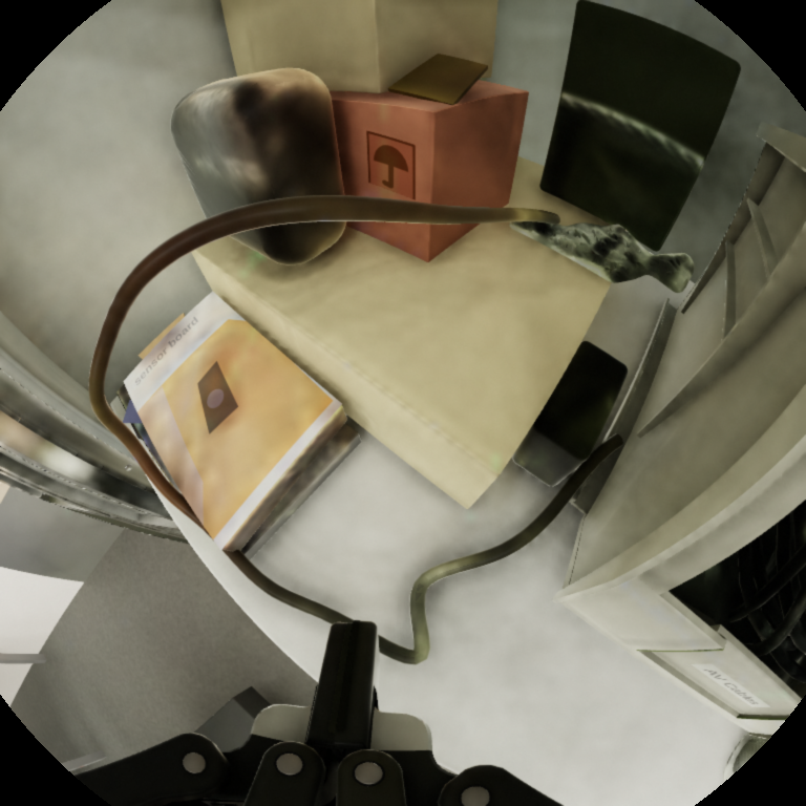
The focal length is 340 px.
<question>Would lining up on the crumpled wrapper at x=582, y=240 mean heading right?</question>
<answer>yes</answer>
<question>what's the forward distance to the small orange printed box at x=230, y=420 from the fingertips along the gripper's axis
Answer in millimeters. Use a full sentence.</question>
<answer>Along the tool axis, the small orange printed box at x=230, y=420 sits beyond the tool tip by 80 millimeters.</answer>
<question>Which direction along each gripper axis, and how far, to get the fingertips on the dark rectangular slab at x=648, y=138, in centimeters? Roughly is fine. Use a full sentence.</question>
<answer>In the end effector's own frame, reaching the dark rectangular slab at x=648, y=138 takes a move of 14 centimeters to the right, 20 centimeters up and 8 centimeters forward.</answer>
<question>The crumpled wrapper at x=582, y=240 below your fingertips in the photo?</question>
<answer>No.</answer>
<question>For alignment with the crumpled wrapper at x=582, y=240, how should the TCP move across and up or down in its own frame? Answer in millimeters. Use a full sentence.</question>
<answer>In the gripper's own frame, pointing the fingers straight at the crumpled wrapper at x=582, y=240 calls for a shift of 107 millimeters to the right and 132 millimeters up.</answer>
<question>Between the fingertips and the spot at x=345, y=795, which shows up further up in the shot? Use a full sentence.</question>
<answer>In the shot, the fingertips appear further up.</answer>
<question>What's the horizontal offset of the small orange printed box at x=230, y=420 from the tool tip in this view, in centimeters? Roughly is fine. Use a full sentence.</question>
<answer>With respect to the gripper tips, the lateral displacement of the small orange printed box at x=230, y=420 is 7 centimeters to the left.</answer>
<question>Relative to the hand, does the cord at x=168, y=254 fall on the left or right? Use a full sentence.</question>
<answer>Relative to the end effector, the cord at x=168, y=254 falls on the left.</answer>
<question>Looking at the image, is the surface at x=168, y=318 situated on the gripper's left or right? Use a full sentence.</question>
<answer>The side of the gripper that the surface at x=168, y=318 is on is the left.</answer>
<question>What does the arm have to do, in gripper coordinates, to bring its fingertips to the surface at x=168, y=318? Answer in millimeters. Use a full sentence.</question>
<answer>The hand-frame displacement from the fingertips to the surface at x=168, y=318 is 155 millimeters to the left, 97 millimeters up and 147 millimeters forward.</answer>
